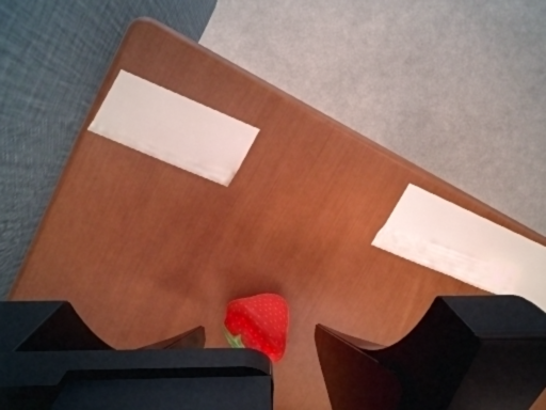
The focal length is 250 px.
[request] Tell me the sideways offset of the spot at (x=524, y=232) relative to the end effector.
[reply] right by 7.4 inches
[request] what correction lines the end effector up with the spot at (x=434, y=278)? horizontal and vertical
[reply] right by 4.8 inches and up by 0.4 inches
[request] how far in front of the tool tip is the spot at (x=414, y=316), along the approach
[reply] 0.8 inches
